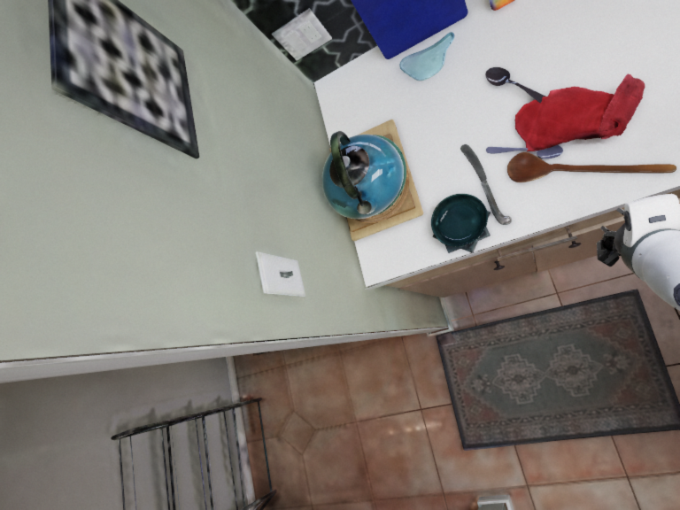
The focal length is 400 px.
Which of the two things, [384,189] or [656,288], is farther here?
[384,189]

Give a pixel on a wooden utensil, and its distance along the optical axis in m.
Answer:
(528, 170), 0.910 m

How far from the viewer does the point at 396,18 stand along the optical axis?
3.319 ft

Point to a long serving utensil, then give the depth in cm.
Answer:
(471, 159), 97.4 cm

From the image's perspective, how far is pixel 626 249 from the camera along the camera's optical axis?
2.063ft

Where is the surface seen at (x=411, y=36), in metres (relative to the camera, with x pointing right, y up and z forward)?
(0.189, 0.580, 1.065)

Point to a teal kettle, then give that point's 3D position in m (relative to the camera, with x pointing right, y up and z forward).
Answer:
(354,199), at (0.034, 0.130, 0.945)

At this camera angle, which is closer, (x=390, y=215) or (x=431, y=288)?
(x=390, y=215)

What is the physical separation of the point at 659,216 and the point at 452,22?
0.73 m

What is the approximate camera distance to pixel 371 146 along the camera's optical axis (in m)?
0.93

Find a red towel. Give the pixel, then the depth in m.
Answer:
[542,129], 0.894 m

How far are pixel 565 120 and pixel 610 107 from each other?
3.22 inches

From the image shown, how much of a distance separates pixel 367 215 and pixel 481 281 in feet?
2.53

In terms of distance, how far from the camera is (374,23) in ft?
3.34

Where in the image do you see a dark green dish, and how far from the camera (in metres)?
(450, 215), 0.967 metres

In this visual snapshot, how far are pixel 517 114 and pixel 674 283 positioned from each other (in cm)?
56.0

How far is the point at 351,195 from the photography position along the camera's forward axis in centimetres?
89.8

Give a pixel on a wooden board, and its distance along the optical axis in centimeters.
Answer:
(409, 214), 101.6 centimeters

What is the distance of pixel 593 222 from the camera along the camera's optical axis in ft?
3.35

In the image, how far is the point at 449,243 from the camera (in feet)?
3.08

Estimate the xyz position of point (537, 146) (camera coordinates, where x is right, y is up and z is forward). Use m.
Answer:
(0.442, 0.242, 0.896)

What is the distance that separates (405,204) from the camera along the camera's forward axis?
1014mm

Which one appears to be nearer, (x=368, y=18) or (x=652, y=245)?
(x=652, y=245)
